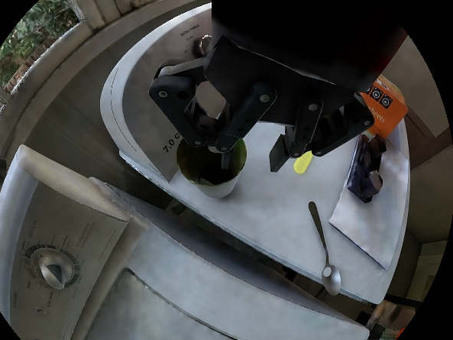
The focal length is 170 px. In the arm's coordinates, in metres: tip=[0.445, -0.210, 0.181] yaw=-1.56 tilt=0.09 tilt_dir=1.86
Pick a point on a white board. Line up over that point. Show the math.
White board: pixel (367, 220)
Going straight down, the gripper lands at: (242, 189)
Error right in the image ≈ 0.240 m
Error up in the image ≈ -0.059 m
Image right, in the arm's axes = (cos(yaw), sin(yaw)) = (cos(-1.56), sin(-1.56)) = (0.011, -1.000)
Image up, in the arm's axes = (-sin(yaw), cos(yaw)) = (1.000, 0.011)
Move = error right * image right + error up * image up = 0.240 * (0.011, -1.000) + (-0.059) * (1.000, 0.011) = (-0.056, -0.241) m
New position = tip + move = (0.445, -0.210) + (-0.056, -0.241) = (0.389, -0.451) m
Distance to move = sqrt((-0.056)^2 + (-0.241)^2) = 0.247 m
Lined up before moving (within 0.02 m)? 0.247 >= 0.02, so no
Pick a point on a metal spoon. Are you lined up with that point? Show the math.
Metal spoon: pixel (329, 282)
Going straight down, the gripper lands at: (242, 189)
Error right in the image ≈ 0.151 m
Error up in the image ≈ -0.155 m
Image right, in the arm's axes = (cos(yaw), sin(yaw)) = (cos(-1.56), sin(-1.56)) = (0.011, -1.000)
Image up, in the arm's axes = (-sin(yaw), cos(yaw)) = (1.000, 0.011)
Move = error right * image right + error up * image up = 0.151 * (0.011, -1.000) + (-0.155) * (1.000, 0.011) = (-0.153, -0.153) m
New position = tip + move = (0.445, -0.210) + (-0.153, -0.153) = (0.292, -0.363) m
Distance to move = sqrt((-0.153)^2 + (-0.153)^2) = 0.216 m
Lined up (within 0.02 m)? 0.216 >= 0.02, so no
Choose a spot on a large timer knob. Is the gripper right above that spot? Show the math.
Large timer knob: pixel (52, 263)
Going straight down, the gripper lands at: (242, 189)
Error right in the image ≈ -0.246 m
Error up in the image ≈ -0.149 m
Image right, in the arm's axes = (cos(yaw), sin(yaw)) = (cos(-1.56), sin(-1.56)) = (0.011, -1.000)
Image up, in the arm's axes = (-sin(yaw), cos(yaw)) = (1.000, 0.011)
Move = error right * image right + error up * image up = -0.246 * (0.011, -1.000) + (-0.149) * (1.000, 0.011) = (-0.152, 0.244) m
New position = tip + move = (0.445, -0.210) + (-0.152, 0.244) = (0.293, 0.034) m
Distance to move = sqrt((-0.152)^2 + 0.244^2) = 0.287 m
Lined up (within 0.02 m)? 0.287 >= 0.02, so no
